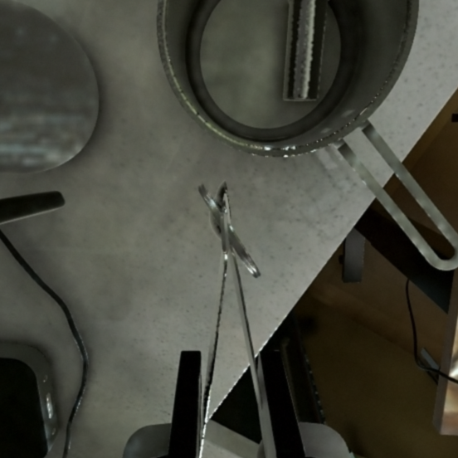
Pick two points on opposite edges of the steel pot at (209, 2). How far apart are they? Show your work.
Physical size ≈ 14.9 cm
Edges: (186, 112), (400, 73)
Size in the image = √((400 − 186)² + (112 − 73)²) = 218 px
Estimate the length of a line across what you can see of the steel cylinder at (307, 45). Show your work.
Physical size ≈ 3.2 cm
Edges: (286, 44), (323, 46)
Size in the image = √((323 − 286)² + (46 − 44)²) = 37 px
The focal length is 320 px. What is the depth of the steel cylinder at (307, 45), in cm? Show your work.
Depth = focal length × physical size ÷ size in the image = 320 × 3.2 ÷ 37 = 27.7 cm
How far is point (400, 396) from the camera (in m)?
0.910
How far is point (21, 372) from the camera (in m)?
0.409
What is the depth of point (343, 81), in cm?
31.0
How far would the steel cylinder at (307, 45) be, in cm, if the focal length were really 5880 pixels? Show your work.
Depth = focal length × physical size ÷ size in the image = 5880 × 3.2 ÷ 37 = 508.5 cm
